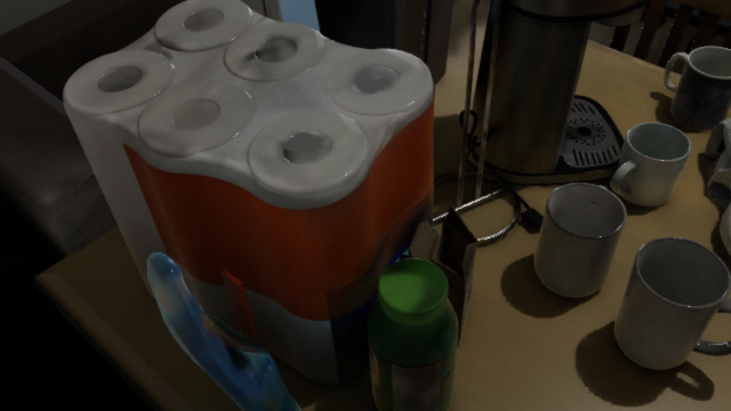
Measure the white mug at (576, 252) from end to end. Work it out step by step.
Real size ≈ 13.4 cm
Edges: (566, 296), (593, 183)
Apparent size = sqrt((593 - 566)^2 + (296 - 183)^2) = 116 px
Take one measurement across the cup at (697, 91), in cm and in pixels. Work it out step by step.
Real size ≈ 11.7 cm
Edges: (697, 47), (697, 129)
Apparent size = 129 - 47 = 82 px
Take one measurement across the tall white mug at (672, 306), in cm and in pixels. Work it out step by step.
Real size ≈ 13.9 cm
Edges: (672, 236), (672, 367)
Apparent size = 367 - 236 = 131 px
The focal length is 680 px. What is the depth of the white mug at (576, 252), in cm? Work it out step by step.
Depth = focal length * real size / apparent size = 680 * 13.4 / 116 = 78.6 cm
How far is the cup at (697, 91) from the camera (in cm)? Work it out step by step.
Depth = focal length * real size / apparent size = 680 * 11.7 / 82 = 97.0 cm
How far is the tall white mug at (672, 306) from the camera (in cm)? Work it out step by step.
Depth = focal length * real size / apparent size = 680 * 13.9 / 131 = 72.2 cm
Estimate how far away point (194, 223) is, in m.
0.611
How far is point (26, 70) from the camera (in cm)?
136.8
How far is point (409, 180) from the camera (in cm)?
64.4
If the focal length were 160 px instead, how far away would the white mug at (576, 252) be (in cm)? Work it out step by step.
Depth = focal length * real size / apparent size = 160 * 13.4 / 116 = 18.5 cm
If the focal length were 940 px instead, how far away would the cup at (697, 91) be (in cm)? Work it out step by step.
Depth = focal length * real size / apparent size = 940 * 11.7 / 82 = 134.1 cm
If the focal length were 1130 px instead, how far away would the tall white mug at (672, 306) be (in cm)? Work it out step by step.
Depth = focal length * real size / apparent size = 1130 * 13.9 / 131 = 119.9 cm
